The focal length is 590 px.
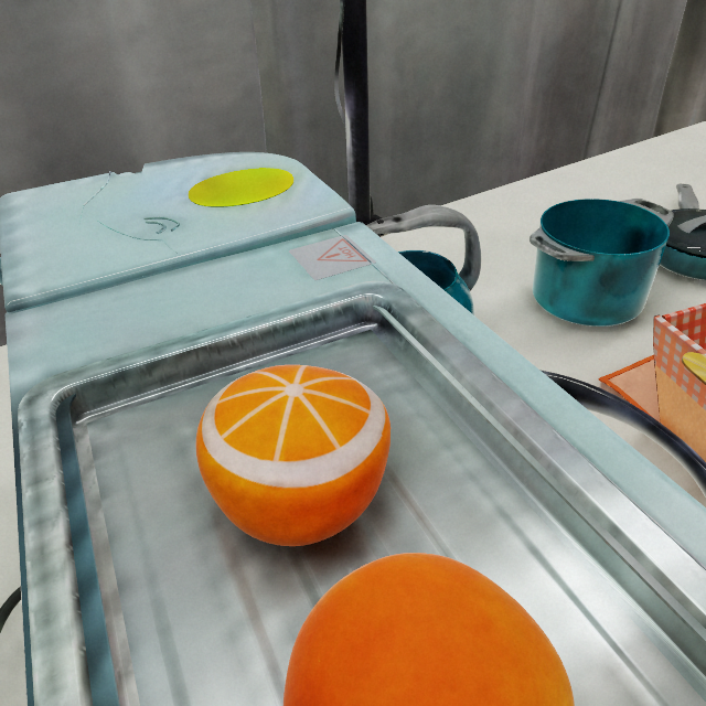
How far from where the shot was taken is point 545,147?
98.6cm

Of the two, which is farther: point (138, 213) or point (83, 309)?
point (138, 213)

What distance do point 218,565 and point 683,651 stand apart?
0.120 metres

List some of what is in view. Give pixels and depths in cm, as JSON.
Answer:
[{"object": "halved orange toy", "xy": [270, 473], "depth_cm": 15.1}, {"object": "teal pot", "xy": [618, 244], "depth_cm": 60.8}]

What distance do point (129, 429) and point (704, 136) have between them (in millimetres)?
1037

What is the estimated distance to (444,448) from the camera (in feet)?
0.641

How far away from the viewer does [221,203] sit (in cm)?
32.7

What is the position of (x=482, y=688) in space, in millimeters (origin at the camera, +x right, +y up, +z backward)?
(22, -58, -101)

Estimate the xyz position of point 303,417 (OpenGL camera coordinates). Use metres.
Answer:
(-0.013, -0.017, -0.158)

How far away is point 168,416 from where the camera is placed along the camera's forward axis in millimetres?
215

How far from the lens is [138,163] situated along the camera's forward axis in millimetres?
728

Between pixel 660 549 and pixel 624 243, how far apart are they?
1.705ft

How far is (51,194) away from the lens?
0.347m

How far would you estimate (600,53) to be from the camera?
924 mm

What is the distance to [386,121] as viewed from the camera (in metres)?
0.796

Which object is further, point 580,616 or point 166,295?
point 166,295

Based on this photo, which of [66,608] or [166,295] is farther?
[166,295]

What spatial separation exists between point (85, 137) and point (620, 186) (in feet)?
2.273
